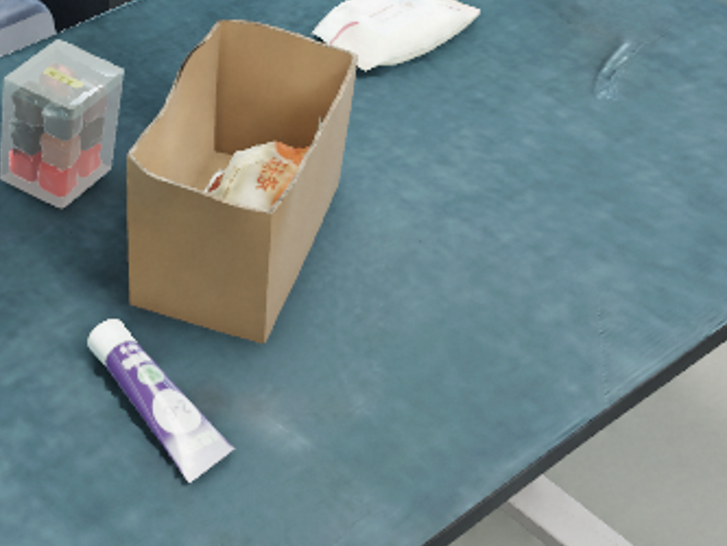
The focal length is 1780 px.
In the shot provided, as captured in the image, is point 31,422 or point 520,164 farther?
point 520,164

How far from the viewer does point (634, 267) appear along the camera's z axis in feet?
5.402

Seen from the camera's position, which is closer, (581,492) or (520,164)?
(520,164)

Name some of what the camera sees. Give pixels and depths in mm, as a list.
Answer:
- cardboard box (239, 68): 1631 mm
- clear plastic box (70, 164): 1600 mm
- toothpaste tube (188, 453): 1413 mm
- white wet wipes pack (400, 9): 1873 mm

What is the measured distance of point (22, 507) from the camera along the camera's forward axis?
1.371 meters

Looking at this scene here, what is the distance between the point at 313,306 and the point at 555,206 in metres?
0.281

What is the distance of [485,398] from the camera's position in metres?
1.504

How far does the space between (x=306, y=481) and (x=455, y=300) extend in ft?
0.842

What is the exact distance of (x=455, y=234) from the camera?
165.6 centimetres

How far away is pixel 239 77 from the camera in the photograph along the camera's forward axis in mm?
1637

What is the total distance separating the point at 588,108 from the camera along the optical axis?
182.3 centimetres

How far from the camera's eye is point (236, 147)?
169.4 centimetres

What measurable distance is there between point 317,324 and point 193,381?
0.129 meters

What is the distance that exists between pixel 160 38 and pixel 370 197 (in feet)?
1.042

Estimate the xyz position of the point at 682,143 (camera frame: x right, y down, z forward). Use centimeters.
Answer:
(32.3, -13.2, 179.5)

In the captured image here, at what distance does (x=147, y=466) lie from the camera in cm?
141.4

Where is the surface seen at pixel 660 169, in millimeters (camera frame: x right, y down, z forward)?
(295, -103, 1760)
